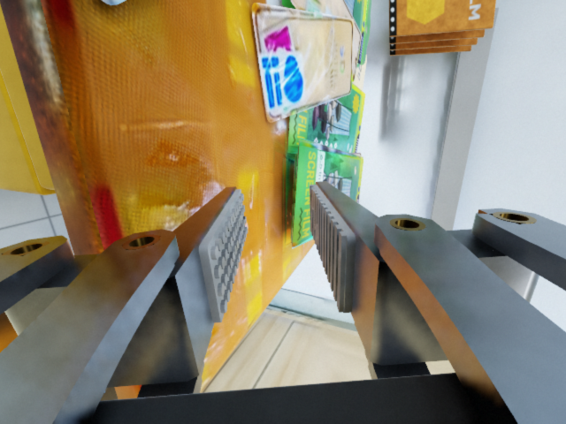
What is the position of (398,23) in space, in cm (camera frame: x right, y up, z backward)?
(25.6, 41.6, -51.2)

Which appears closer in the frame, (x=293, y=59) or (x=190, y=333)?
(x=190, y=333)

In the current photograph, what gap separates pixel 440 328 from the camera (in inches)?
0.93

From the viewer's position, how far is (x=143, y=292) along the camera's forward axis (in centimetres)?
3.1

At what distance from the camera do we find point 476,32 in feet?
1.641

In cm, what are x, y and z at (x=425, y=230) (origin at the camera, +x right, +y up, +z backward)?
(2.5, -0.3, -4.0)

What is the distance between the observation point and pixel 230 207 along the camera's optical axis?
0.078m

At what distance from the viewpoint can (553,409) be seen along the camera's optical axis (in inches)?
0.58

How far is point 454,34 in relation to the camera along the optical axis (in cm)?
51.5

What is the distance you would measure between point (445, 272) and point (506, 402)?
0.015 metres

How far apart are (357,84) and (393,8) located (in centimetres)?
31.3

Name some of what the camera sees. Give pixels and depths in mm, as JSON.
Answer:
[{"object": "beige rectangular packet", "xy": [300, 65], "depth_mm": 203}]

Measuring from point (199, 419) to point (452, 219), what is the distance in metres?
0.891

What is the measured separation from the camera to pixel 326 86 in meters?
0.245

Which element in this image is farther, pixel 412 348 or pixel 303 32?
pixel 303 32

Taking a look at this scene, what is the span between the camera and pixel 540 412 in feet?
0.048

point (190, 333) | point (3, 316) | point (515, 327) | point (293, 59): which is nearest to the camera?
point (515, 327)

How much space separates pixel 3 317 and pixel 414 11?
0.808 meters
